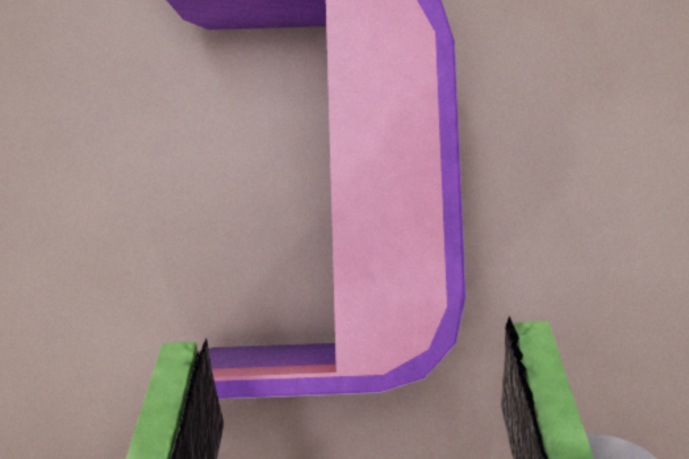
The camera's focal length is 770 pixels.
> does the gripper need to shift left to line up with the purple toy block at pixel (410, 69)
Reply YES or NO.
NO
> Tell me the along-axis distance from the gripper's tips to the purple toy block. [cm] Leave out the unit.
5.9
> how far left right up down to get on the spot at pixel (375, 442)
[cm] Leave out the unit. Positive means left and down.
[-0.5, 7.1]
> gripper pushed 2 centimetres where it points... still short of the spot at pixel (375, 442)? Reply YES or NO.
YES
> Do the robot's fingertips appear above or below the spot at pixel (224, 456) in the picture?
above
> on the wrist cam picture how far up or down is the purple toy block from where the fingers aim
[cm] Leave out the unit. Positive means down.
-4.2
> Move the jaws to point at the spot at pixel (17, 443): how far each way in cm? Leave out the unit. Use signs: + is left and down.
[10.1, 7.0]
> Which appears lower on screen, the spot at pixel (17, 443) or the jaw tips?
the spot at pixel (17, 443)
